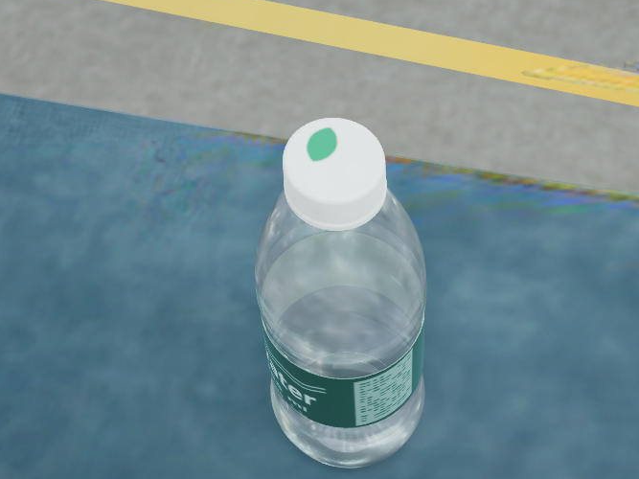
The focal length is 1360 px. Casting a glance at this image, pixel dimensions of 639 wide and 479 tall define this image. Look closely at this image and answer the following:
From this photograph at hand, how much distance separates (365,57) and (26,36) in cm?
41.6

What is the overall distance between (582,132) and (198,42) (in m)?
0.478

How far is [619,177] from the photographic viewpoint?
1.576 m

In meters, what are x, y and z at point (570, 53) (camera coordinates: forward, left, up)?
(1.664, -0.310, 0.230)

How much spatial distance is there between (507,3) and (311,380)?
1.264m

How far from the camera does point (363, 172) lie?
16.48 inches

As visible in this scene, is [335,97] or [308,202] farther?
[335,97]

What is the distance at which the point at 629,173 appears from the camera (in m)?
1.579

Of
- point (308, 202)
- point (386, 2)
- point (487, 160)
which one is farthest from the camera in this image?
point (386, 2)

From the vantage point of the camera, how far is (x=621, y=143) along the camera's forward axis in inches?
63.00

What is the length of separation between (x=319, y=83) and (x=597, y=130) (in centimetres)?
33.7

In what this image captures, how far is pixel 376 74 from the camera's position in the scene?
1640 millimetres

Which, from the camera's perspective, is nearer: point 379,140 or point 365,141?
point 365,141

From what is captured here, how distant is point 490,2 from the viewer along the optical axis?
170.0cm

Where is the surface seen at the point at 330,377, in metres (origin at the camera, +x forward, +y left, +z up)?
(0.502, -0.004, -0.051)

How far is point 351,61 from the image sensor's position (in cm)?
164.8

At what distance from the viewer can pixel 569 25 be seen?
1.685 metres

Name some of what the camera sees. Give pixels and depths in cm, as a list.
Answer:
- clear water bottle (332, 283): 44.9 cm
